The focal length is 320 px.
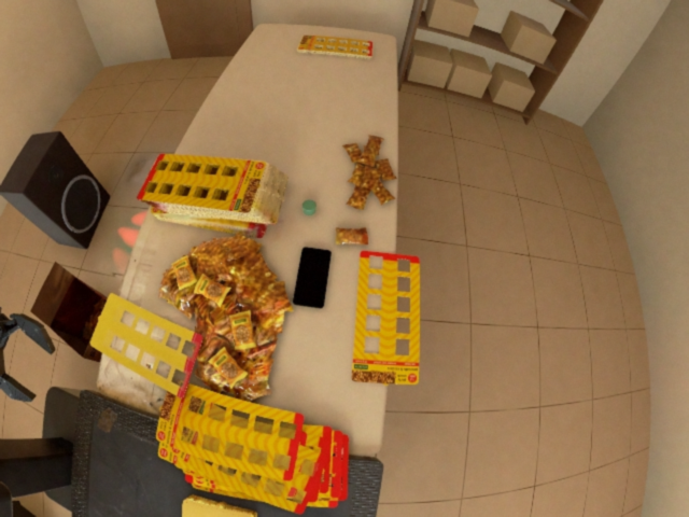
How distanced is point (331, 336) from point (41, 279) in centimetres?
204.3

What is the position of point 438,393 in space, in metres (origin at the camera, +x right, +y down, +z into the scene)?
(0.452, 0.649, 1.383)

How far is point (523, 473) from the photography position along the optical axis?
47.63 inches

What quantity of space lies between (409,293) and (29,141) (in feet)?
6.854

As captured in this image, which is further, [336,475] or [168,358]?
[168,358]

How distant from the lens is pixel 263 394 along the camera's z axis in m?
0.655

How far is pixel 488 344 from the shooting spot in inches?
59.24

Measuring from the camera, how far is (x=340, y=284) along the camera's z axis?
789 millimetres

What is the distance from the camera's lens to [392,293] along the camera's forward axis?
788 millimetres

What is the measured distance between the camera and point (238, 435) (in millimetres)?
584

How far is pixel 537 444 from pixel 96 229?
287.6 cm

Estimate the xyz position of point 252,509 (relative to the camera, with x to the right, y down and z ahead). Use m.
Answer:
(-0.205, 0.561, 0.531)

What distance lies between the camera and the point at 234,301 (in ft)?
2.292

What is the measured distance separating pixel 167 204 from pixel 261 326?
398 mm

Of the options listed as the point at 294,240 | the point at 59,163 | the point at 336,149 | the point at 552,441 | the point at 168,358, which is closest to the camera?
the point at 168,358

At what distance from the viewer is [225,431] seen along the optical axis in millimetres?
585

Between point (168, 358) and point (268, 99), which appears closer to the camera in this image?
point (168, 358)
